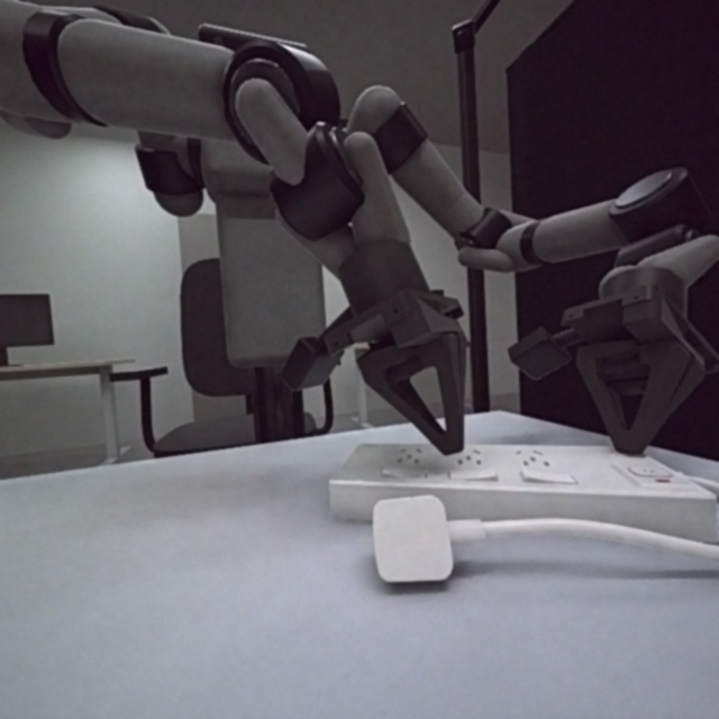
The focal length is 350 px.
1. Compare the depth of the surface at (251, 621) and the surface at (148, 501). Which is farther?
surface at (148, 501)
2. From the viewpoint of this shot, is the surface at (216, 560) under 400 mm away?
yep
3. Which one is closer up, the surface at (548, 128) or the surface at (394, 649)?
surface at (394, 649)
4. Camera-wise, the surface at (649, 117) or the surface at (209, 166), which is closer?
surface at (209, 166)
